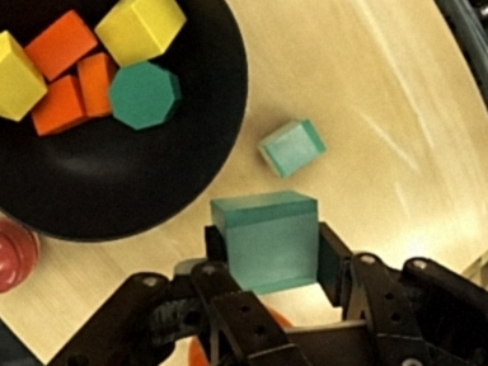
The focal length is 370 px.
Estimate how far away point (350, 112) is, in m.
0.243
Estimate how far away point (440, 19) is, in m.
0.220
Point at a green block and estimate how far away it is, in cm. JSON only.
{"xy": [261, 225], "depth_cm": 14.0}
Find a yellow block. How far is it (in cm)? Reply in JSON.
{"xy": [134, 20], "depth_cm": 17.3}
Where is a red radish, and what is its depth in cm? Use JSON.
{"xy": [14, 250], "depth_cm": 22.1}
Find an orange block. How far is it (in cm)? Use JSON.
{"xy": [60, 41], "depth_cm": 18.3}
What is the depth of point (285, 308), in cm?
28.7
